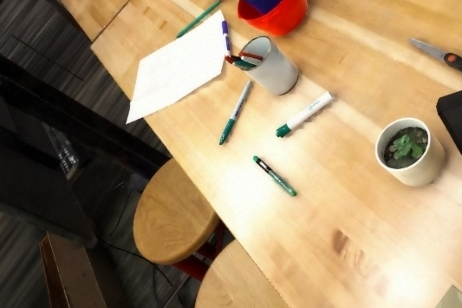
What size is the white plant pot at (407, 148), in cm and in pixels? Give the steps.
True span ≈ 9.4 cm
Opposite edges: (385, 127), (435, 177)
Apparent span = √((435 − 385)² + (177 − 127)²) = 71 px
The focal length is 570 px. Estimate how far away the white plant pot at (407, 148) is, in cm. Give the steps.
Depth = focal length × true span ÷ apparent span = 570 × 9.4 ÷ 71 = 75.5 cm
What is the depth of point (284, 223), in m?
0.881
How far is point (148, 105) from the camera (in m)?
1.307
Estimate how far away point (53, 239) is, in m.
2.573
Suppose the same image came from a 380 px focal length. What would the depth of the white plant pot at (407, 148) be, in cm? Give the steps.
Depth = focal length × true span ÷ apparent span = 380 × 9.4 ÷ 71 = 50.3 cm
